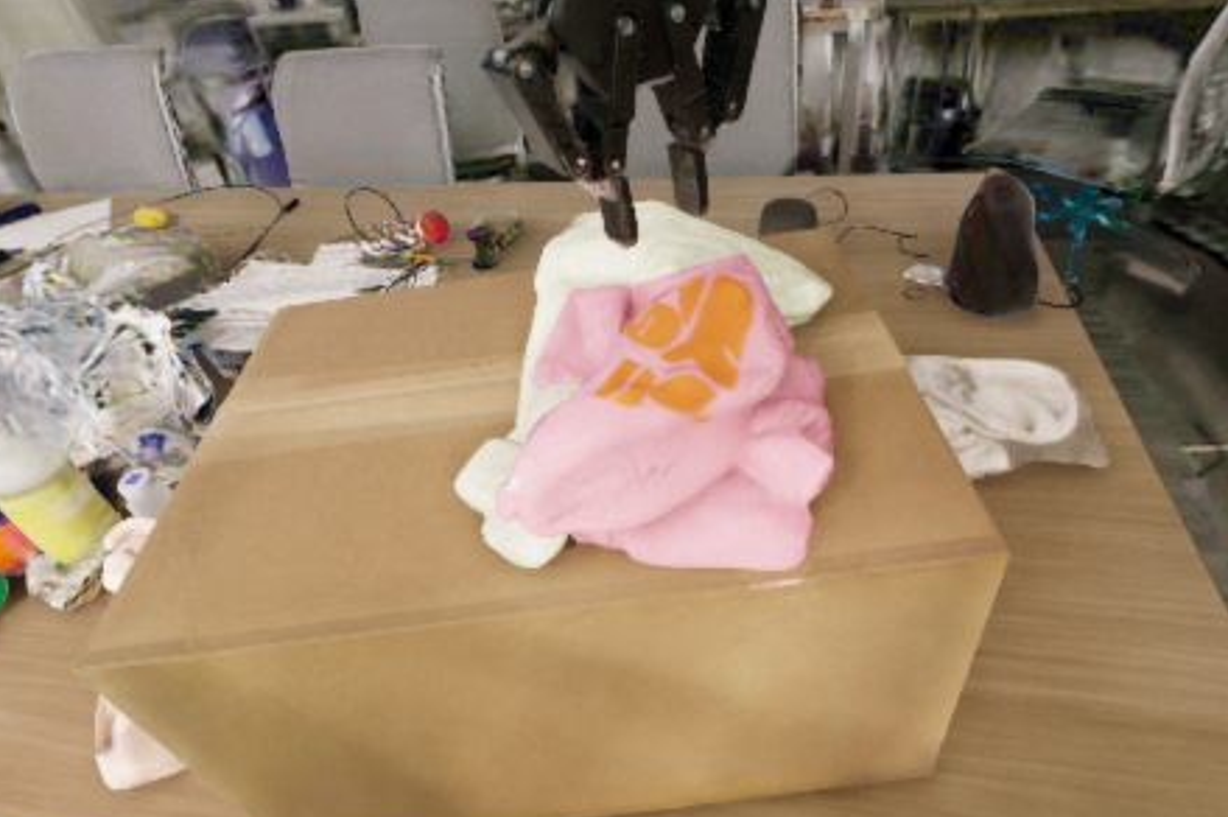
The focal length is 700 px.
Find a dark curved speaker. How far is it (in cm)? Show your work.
Position in the image: (980, 256)
Edges: (983, 315), (1018, 182)
Size in the image = √((1018 - 983)² + (315 - 182)²) = 138 px
Physical size ≈ 17.1 cm
Distance = focal length · physical size / size in the image = 700 · 17.1 / 138 = 86.7 cm
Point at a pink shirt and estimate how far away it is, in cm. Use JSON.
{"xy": [681, 390], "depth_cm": 33.5}
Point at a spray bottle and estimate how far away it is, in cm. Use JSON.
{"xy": [20, 479], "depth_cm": 65.6}
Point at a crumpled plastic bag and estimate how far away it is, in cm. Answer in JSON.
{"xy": [149, 356], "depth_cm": 87.5}
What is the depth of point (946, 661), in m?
0.392
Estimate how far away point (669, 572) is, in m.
0.344
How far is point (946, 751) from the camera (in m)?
0.504
